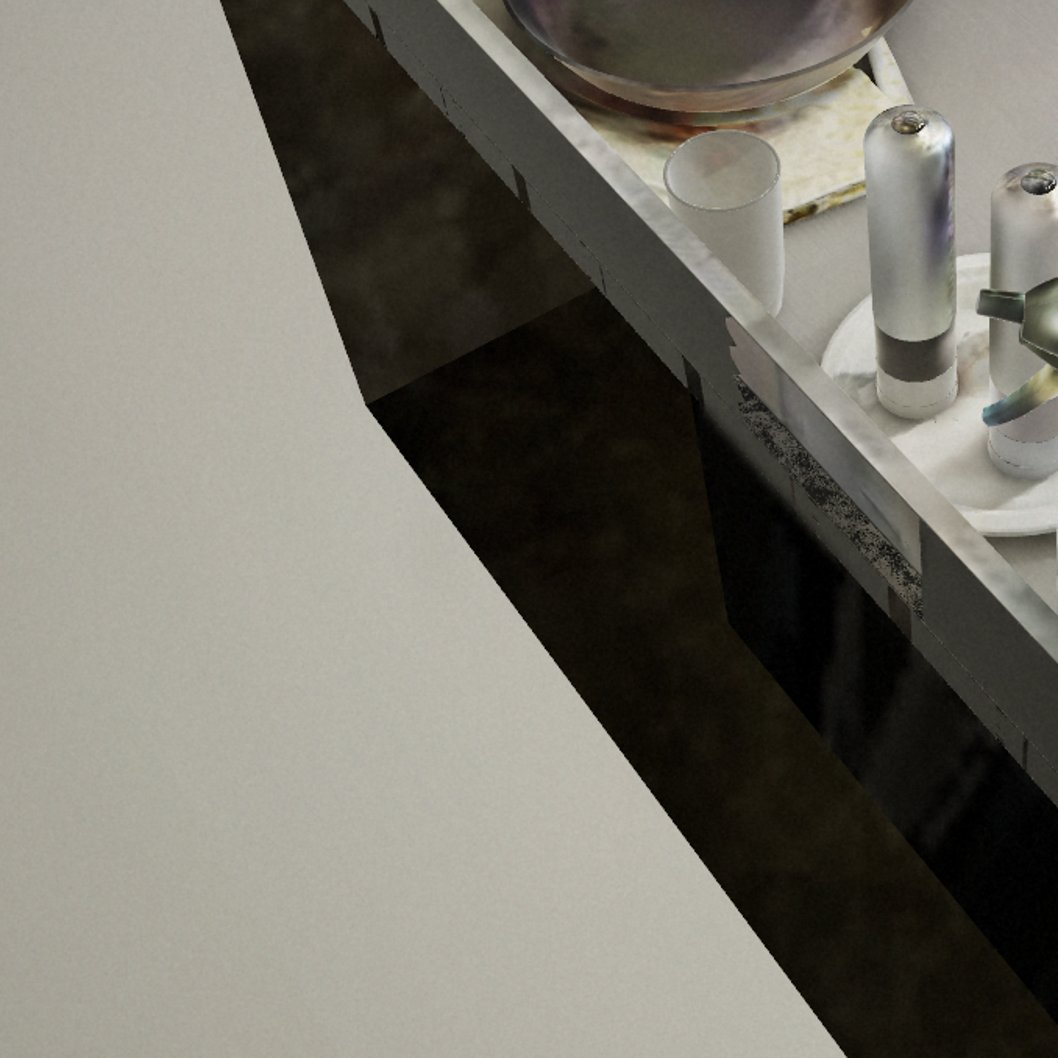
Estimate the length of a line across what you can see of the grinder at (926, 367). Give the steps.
Actual size: about 4.8 cm
Edges: (877, 370), (956, 366)
Apparent size = sqrt((956 - 877)^2 + (370 - 366)^2) = 79 px
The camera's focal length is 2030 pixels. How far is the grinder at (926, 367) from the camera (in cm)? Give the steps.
Depth = focal length * actual size / apparent size = 2030 * 4.8 / 79 = 123.3 cm
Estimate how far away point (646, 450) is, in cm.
245.3
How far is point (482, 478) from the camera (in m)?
2.441
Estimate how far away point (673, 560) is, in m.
2.348
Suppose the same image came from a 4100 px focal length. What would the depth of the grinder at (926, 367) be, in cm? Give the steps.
Depth = focal length * actual size / apparent size = 4100 * 4.8 / 79 = 249.1 cm
